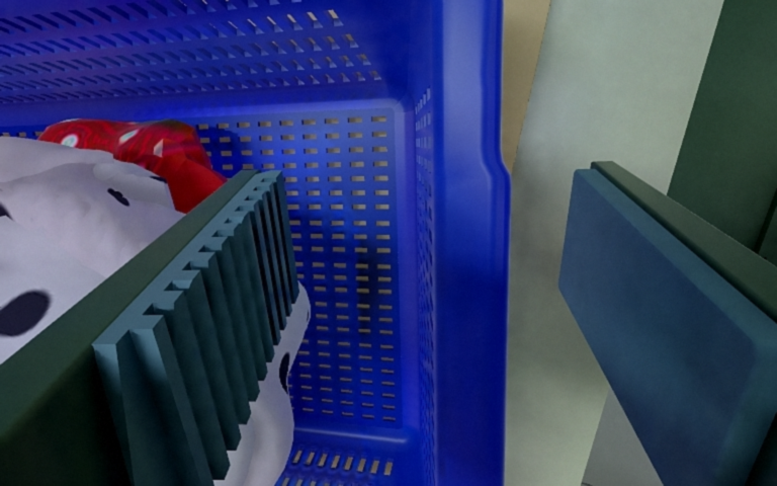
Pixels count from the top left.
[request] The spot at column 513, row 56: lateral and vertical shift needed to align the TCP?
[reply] Right 44 millimetres / up 17 millimetres
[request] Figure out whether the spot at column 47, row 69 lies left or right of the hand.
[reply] Left
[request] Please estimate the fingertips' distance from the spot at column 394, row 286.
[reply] 161 millimetres
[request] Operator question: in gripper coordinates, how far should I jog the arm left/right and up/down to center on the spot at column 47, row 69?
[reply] Left 165 millimetres / up 12 millimetres
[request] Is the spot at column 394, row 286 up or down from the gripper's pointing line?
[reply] Down
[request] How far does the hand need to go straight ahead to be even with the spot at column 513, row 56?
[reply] 155 millimetres
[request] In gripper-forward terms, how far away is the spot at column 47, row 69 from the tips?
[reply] 140 millimetres
